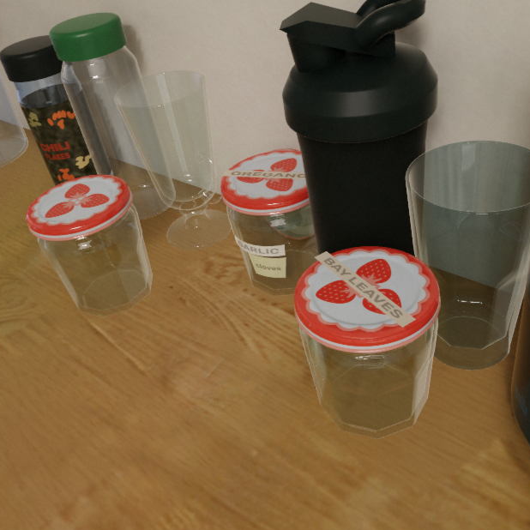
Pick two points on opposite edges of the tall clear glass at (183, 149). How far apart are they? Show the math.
Actual size ≈ 15.9 cm
Edges: (154, 73), (218, 242)
Size in pixels = sqrt((218 - 154)^2 + (242 - 73)^2) = 181 px
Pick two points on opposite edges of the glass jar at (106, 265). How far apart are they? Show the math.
Actual size ≈ 7.2 cm
Edges: (61, 281), (146, 251)
Size in pixels = sqrt((146 - 61)^2 + (281 - 251)^2) = 90 px
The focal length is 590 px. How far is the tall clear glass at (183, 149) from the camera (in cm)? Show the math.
Distance from the camera = focal length * actual size / size in pixels = 590 * 15.9 / 181 = 51.8 cm
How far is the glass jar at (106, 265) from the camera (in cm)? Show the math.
Distance from the camera = focal length * actual size / size in pixels = 590 * 7.2 / 90 = 47.2 cm
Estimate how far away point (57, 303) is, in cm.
52.1
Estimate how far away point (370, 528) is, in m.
0.32
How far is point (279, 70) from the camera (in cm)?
47.5
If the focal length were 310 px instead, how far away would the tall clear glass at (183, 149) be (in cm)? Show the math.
Distance from the camera = focal length * actual size / size in pixels = 310 * 15.9 / 181 = 27.2 cm
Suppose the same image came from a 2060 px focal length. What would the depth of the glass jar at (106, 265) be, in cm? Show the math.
Distance from the camera = focal length * actual size / size in pixels = 2060 * 7.2 / 90 = 164.8 cm
